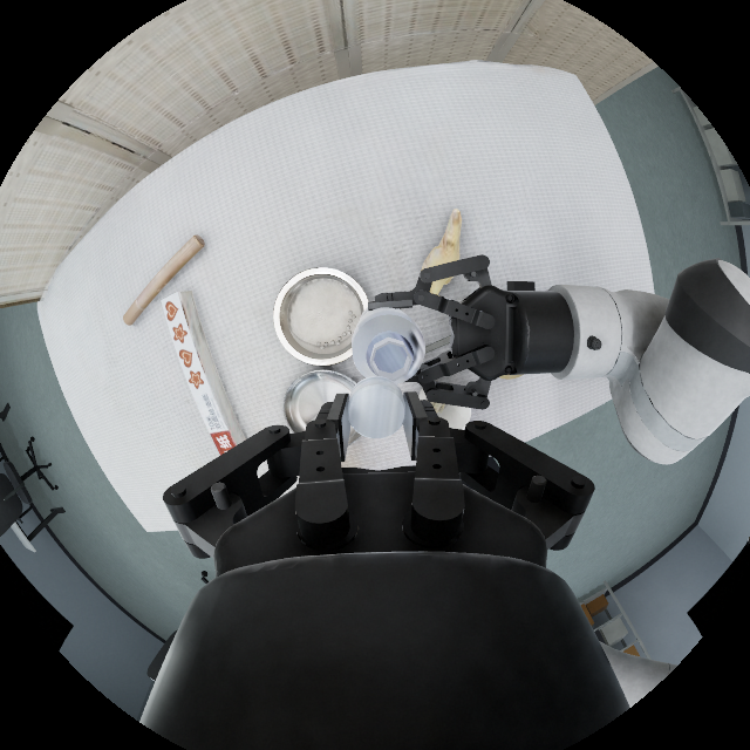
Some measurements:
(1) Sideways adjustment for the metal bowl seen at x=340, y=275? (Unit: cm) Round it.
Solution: My estimate is 5 centimetres to the left.
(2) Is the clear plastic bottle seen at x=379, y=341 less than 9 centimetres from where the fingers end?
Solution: yes
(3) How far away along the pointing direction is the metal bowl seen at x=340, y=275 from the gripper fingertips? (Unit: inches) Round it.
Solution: Something like 10 inches.
